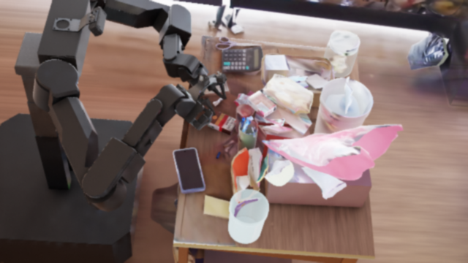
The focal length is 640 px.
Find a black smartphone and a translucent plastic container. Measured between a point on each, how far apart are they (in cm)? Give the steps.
Black smartphone: at (187, 180), depth: about 204.7 cm
Translucent plastic container: at (251, 221), depth: about 198.8 cm
Gap across the image: about 23.7 cm
Depth gap = 204.7 - 198.8 = 5.9 cm
Straight-line distance = sqrt(gap across the image^2 + depth gap^2) = sqrt(23.7^2 + 5.9^2) = 24.4 cm
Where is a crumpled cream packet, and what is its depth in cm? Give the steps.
Location: (288, 99)
Opposite edges: (269, 81), (310, 108)
Span in the image = sqrt((310 - 269)^2 + (108 - 81)^2) = 49 px
Physical span: about 17.1 cm
Distance = focal length * physical span / span in the image = 640 * 17.1 / 49 = 223.3 cm
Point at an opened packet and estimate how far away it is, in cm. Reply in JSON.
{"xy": [242, 166], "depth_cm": 203.5}
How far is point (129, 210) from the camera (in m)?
2.521
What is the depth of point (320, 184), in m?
1.800
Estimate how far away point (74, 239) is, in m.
2.423
